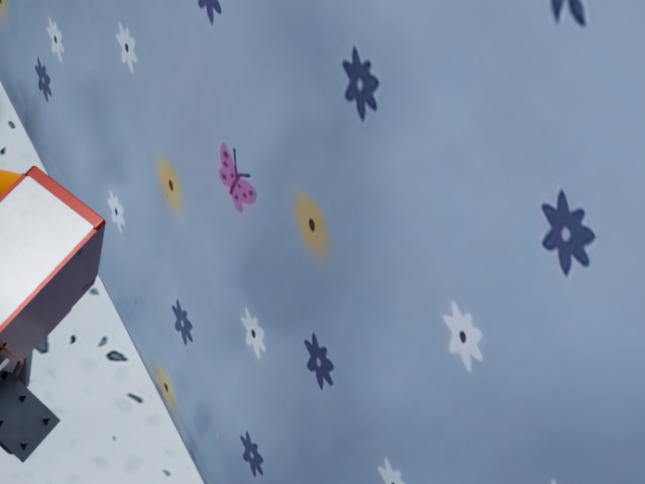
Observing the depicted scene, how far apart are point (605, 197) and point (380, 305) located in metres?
0.229

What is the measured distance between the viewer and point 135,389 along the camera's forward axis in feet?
3.795

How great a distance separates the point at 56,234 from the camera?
567 millimetres

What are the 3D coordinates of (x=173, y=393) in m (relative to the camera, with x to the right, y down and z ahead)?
(-0.136, 0.138, 1.136)

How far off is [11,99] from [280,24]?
1.964 ft

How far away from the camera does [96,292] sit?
1201 millimetres

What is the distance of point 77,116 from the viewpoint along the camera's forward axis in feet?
3.750

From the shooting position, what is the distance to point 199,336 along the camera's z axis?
3.416 ft

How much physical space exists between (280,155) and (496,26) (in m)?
0.254

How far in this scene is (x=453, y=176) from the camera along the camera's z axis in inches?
26.17

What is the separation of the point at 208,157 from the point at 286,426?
20.9cm

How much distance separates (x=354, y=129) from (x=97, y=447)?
505 millimetres

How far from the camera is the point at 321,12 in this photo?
2.406 feet

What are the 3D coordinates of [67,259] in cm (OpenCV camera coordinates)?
(-11.4, 0.8, 56.3)

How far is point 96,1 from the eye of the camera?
1.024 metres

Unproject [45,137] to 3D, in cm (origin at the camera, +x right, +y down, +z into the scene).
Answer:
(-27.2, -10.2, 124.2)

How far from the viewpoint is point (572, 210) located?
23.20 inches
